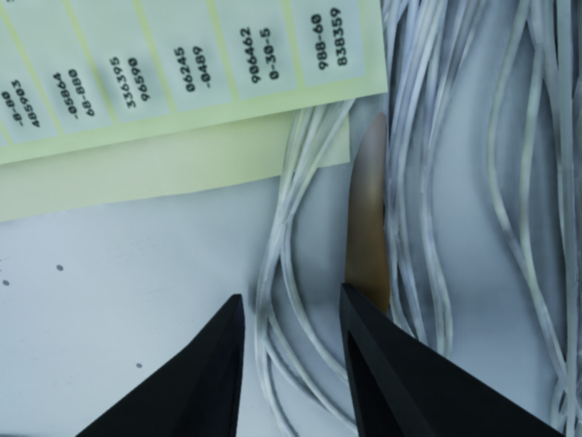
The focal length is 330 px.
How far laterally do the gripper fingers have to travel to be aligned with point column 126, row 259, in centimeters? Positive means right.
-5.7
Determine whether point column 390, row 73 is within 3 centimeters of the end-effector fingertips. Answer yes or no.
no
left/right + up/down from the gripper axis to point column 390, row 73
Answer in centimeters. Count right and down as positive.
[2.5, -7.0]
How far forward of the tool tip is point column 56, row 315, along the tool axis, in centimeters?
1.2
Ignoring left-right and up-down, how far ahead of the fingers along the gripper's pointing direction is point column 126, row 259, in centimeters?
1.2
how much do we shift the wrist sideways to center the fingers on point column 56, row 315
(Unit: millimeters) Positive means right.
-91
